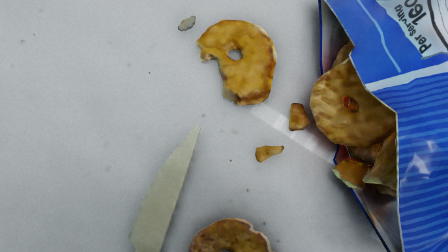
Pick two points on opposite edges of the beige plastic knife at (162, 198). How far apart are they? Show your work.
Real size ≈ 1.5 cm
Edges: (146, 192), (175, 203)
Size in the image = √((175 - 146)² + (203 - 192)²) = 31 px
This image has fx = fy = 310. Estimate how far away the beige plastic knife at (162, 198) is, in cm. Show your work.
Depth = focal length · real size / size in the image = 310 · 1.5 / 31 = 15.0 cm
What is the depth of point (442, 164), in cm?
9.9
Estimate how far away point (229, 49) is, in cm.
14.9
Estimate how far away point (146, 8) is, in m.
0.153
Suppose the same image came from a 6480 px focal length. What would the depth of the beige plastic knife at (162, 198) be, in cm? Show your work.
Depth = focal length · real size / size in the image = 6480 · 1.5 / 31 = 313.5 cm
